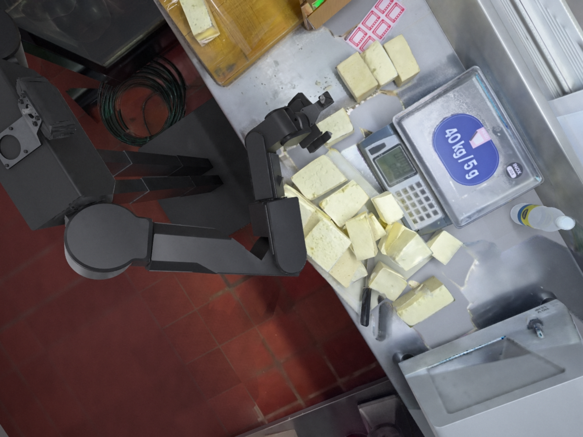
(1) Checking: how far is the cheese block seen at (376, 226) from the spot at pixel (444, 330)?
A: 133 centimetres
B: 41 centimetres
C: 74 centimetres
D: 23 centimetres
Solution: B: 41 centimetres
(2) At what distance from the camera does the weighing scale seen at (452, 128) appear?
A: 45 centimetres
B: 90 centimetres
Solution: B: 90 centimetres
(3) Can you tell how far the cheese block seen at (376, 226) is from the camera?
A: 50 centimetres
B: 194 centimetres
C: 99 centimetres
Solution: C: 99 centimetres
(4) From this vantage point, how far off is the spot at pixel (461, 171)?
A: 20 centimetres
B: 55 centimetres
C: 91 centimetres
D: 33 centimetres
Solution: C: 91 centimetres
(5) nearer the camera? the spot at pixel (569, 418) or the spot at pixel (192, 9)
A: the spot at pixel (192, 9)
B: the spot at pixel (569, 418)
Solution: B: the spot at pixel (569, 418)
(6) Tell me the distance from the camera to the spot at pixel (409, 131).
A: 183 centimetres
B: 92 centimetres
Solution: B: 92 centimetres
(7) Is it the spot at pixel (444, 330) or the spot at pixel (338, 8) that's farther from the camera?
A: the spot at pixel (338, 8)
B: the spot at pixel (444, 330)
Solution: B: the spot at pixel (444, 330)
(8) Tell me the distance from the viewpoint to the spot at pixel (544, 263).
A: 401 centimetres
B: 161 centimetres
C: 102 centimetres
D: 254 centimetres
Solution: C: 102 centimetres
